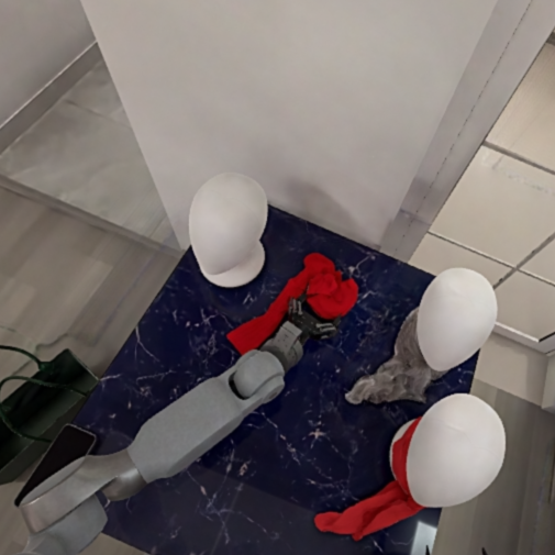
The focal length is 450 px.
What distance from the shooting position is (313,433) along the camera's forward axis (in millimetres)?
1061

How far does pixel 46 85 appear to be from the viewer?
2.30 meters

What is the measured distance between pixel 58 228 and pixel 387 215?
156.4 centimetres

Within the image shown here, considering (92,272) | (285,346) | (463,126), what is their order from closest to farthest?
(285,346) < (463,126) < (92,272)

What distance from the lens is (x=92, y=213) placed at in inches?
84.59

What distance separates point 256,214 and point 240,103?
25.1 centimetres

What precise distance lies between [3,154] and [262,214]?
5.830ft

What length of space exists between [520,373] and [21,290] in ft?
6.83

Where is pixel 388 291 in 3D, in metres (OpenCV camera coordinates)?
(0.307, 0.034, 1.182)

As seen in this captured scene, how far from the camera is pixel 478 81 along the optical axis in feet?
2.94

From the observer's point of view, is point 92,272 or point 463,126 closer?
point 463,126

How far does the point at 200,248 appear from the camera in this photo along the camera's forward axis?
1.01 m

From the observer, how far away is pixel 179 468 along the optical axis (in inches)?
34.06

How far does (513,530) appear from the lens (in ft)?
5.38

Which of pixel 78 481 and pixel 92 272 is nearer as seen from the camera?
pixel 78 481

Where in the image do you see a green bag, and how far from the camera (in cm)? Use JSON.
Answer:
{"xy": [20, 420], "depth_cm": 179.7}

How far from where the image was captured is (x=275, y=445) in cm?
105.5

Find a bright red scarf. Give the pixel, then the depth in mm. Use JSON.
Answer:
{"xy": [329, 299], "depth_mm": 1132}

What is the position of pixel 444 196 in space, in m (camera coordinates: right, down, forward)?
(0.516, -0.252, 1.285)
